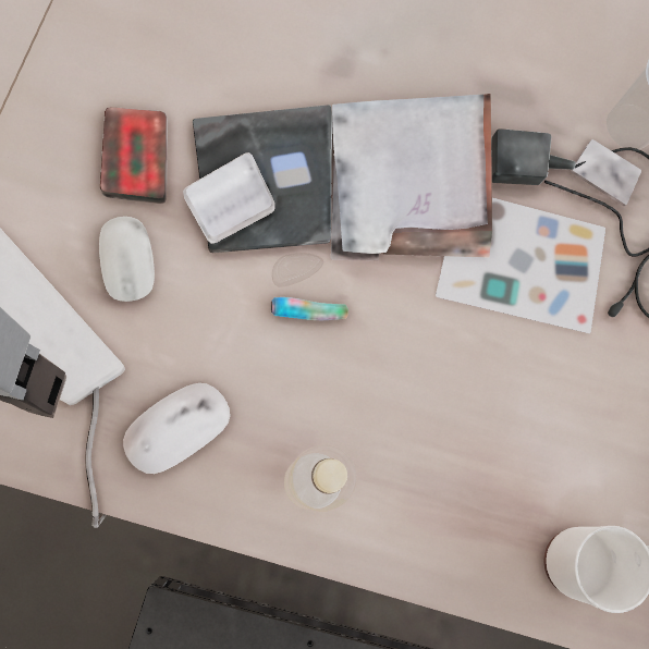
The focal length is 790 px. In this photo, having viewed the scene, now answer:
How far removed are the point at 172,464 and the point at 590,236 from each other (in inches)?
23.52

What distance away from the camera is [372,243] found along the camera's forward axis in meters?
0.97

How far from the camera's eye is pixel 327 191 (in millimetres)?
983

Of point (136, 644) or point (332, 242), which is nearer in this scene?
point (332, 242)

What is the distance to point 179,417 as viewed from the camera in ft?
2.90

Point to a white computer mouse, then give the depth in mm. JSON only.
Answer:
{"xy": [178, 439], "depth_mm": 879}

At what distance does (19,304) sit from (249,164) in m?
0.31

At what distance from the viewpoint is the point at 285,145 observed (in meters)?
0.99

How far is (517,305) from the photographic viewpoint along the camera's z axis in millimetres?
986

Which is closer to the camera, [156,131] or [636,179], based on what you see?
[156,131]

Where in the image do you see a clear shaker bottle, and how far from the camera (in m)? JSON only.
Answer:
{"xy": [634, 107], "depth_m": 0.978}

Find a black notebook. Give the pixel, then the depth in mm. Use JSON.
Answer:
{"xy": [288, 162], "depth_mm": 986}

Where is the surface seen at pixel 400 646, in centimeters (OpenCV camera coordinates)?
(12.8, 54.5, 133.5)

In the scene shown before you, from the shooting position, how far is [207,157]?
977 mm

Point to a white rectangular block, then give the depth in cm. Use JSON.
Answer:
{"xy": [232, 206], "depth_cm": 94.6}

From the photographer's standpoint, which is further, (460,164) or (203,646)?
(203,646)

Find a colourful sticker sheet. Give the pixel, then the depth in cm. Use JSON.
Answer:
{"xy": [521, 266], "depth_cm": 99.8}

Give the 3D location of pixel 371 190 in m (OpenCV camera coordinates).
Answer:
(0.059, -0.168, 0.983)

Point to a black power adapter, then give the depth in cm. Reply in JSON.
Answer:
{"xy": [528, 149], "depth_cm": 100.7}

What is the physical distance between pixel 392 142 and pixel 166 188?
0.29 m

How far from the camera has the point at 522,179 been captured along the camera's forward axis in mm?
1007

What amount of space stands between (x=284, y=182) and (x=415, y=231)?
0.569 feet

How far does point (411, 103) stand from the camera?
0.99 meters
